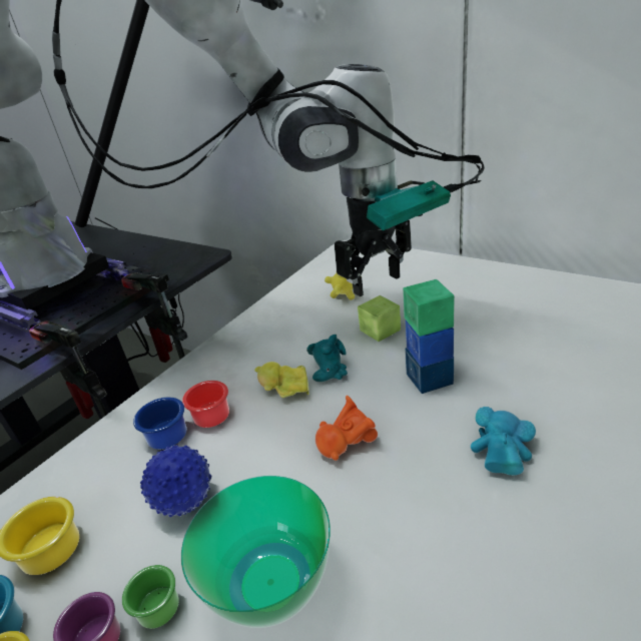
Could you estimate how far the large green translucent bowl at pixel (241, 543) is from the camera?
58.4 cm
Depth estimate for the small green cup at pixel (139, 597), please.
55.0 cm
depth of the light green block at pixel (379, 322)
88.7 cm
